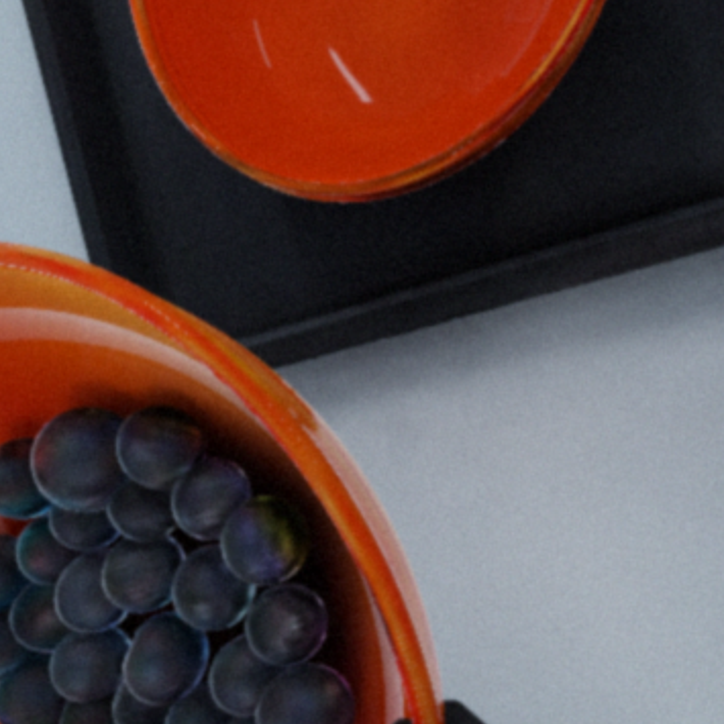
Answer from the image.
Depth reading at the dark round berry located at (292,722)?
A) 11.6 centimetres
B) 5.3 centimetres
A) 11.6 centimetres
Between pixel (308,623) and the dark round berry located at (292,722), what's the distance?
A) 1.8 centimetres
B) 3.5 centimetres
A) 1.8 centimetres
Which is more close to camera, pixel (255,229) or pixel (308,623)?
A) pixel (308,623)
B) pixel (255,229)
A) pixel (308,623)
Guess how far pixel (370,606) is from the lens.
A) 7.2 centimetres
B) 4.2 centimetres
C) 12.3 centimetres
C) 12.3 centimetres
